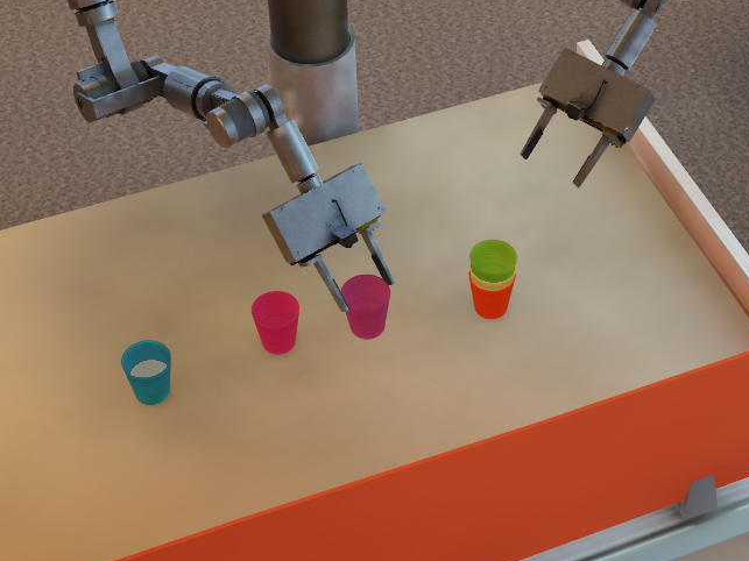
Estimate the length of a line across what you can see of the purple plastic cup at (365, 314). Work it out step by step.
Real span ≈ 10.1 cm
Endpoints: (365, 274), (365, 339)
Span in the image = 339 - 274 = 65 px
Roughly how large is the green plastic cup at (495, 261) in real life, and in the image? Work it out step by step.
Real span ≈ 7.4 cm
Endpoints: (470, 261), (516, 261)
Span in the image = 516 - 470 = 46 px
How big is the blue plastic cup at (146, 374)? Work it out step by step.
Real span ≈ 10.1 cm
Endpoints: (146, 340), (146, 405)
Span in the image = 405 - 340 = 65 px
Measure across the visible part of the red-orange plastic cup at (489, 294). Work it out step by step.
Real span ≈ 6.2 cm
Endpoints: (471, 294), (510, 296)
Span in the image = √((510 - 471)² + (296 - 294)²) = 39 px
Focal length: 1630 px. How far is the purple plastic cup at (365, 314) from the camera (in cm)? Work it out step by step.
Depth = focal length · real span / span in the image = 1630 · 10.1 / 65 = 253.3 cm
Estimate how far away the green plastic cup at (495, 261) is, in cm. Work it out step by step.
Depth = focal length · real span / span in the image = 1630 · 7.4 / 46 = 262.2 cm
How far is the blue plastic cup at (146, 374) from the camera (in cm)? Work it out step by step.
Depth = focal length · real span / span in the image = 1630 · 10.1 / 65 = 253.3 cm
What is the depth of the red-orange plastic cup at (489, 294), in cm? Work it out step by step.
Depth = focal length · real span / span in the image = 1630 · 6.2 / 39 = 259.1 cm
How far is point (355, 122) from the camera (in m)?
3.042
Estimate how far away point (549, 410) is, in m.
2.538
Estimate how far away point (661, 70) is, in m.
4.216
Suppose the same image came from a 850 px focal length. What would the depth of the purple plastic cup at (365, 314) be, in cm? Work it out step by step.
Depth = focal length · real span / span in the image = 850 · 10.1 / 65 = 132.1 cm
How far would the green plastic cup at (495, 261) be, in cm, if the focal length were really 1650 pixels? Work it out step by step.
Depth = focal length · real span / span in the image = 1650 · 7.4 / 46 = 265.4 cm
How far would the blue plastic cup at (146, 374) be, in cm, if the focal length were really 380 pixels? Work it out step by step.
Depth = focal length · real span / span in the image = 380 · 10.1 / 65 = 59.0 cm
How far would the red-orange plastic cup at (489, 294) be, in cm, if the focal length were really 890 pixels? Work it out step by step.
Depth = focal length · real span / span in the image = 890 · 6.2 / 39 = 141.5 cm
